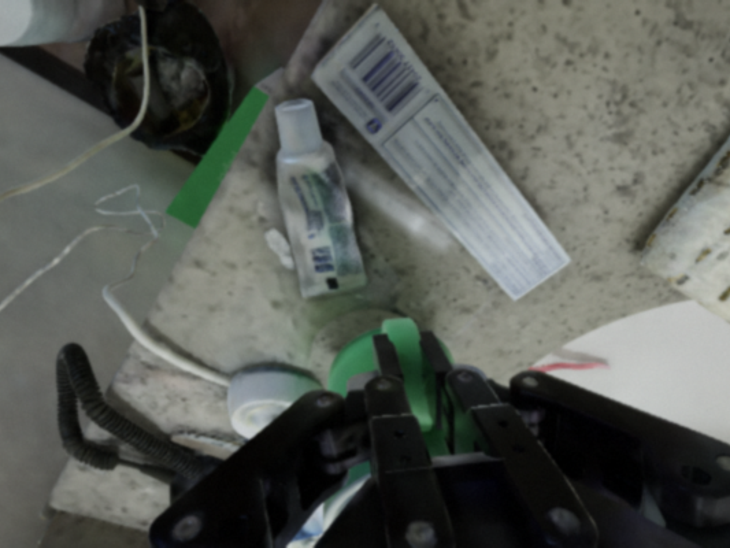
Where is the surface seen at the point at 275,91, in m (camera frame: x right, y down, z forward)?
(-0.039, -0.080, 0.187)

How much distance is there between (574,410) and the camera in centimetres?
11.4

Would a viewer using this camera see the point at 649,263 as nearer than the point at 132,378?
Yes

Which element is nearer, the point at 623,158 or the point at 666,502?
the point at 666,502

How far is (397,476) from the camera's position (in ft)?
0.29

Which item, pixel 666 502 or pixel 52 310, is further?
pixel 52 310

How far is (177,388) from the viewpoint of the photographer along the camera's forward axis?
27.1 cm

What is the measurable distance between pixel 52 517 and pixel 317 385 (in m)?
0.25

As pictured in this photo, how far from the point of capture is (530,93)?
0.637ft

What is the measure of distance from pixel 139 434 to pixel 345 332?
5.86 inches

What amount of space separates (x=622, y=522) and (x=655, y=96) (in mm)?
196

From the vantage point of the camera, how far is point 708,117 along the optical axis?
20.5cm

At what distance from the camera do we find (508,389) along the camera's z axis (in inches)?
5.26

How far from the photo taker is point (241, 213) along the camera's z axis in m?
0.21

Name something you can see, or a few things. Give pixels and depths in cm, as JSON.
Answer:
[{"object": "small white scrap", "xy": [275, 245], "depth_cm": 22.2}, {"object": "small white tube", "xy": [323, 210], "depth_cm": 20.2}, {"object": "white cable", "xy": [147, 343], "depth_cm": 23.6}, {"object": "white toothpaste box", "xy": [385, 96], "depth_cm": 16.2}]

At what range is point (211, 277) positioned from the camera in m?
0.23

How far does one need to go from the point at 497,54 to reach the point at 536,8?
0.02m

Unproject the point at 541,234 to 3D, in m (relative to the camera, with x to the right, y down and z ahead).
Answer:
(0.082, -0.018, 0.198)
